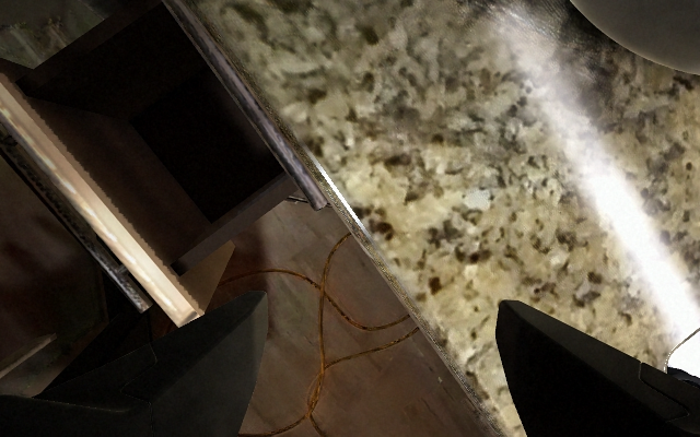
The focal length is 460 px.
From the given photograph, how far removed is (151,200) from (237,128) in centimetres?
18.4

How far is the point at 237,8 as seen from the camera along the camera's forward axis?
18.8cm

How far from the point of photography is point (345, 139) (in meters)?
0.20

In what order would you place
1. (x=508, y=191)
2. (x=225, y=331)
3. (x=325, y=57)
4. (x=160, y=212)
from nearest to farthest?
(x=225, y=331) → (x=325, y=57) → (x=508, y=191) → (x=160, y=212)

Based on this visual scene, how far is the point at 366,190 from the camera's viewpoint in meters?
0.21

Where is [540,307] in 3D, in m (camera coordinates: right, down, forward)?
(0.094, 0.044, 0.227)

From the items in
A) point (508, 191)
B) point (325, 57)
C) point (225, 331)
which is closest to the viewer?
point (225, 331)

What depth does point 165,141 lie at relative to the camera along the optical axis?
0.57 metres

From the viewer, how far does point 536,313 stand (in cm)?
9.7

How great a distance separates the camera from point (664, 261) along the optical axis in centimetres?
23.4

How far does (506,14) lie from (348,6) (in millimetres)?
72

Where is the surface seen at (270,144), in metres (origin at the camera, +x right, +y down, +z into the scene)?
(-0.045, -0.042, 0.264)

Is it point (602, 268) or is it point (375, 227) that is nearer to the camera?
point (375, 227)

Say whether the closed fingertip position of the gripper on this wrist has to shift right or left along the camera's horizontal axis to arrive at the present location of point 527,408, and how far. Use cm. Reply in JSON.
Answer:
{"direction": "right", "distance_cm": 2.7}

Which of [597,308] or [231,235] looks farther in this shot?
[231,235]

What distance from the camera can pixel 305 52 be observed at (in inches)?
7.65

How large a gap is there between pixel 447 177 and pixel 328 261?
87.5cm

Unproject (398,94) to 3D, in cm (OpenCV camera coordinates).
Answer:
(2.1, -5.5, 20.3)

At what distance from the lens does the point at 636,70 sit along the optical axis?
0.22m

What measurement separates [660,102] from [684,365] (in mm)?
326

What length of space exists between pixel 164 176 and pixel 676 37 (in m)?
0.50

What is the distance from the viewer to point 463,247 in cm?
21.6

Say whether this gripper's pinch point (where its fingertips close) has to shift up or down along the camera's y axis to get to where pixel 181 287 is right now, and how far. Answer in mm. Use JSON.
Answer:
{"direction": "down", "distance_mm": 30}

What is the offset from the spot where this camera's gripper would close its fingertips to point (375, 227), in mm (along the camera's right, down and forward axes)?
(4, -19, 98)

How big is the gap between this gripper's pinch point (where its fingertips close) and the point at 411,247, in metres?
0.10

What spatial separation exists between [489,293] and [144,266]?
249 mm

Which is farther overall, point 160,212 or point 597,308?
point 160,212
